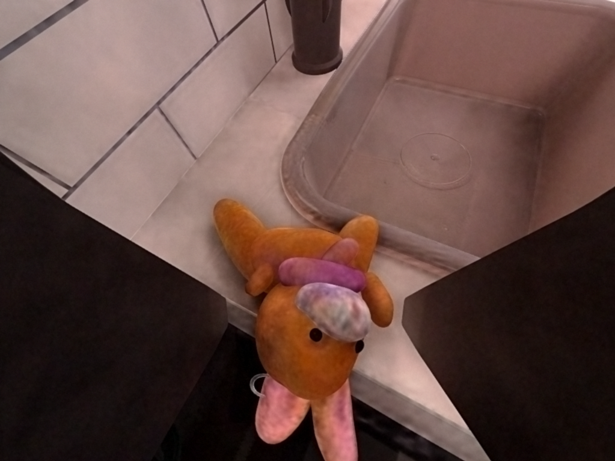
Give the 3D distance separating point column 249, row 232 and the orange brown stuffed bunny at column 301, row 326.
Approximately 4.8 cm.
Which has the lower depth value, point column 435, row 71 or the orange brown stuffed bunny at column 301, row 326?
Should be the orange brown stuffed bunny at column 301, row 326.
What depth would a depth sensor at the camera report for point column 257, row 413?
Roughly 8.3 cm from the viewpoint.
Can you tell me whether point column 543, row 135 or point column 249, row 232 is closer to the camera?
That's point column 249, row 232.
Is point column 364, row 264 nearer the camera than point column 423, row 110, or is it the reverse?
Point column 364, row 264 sits closer.
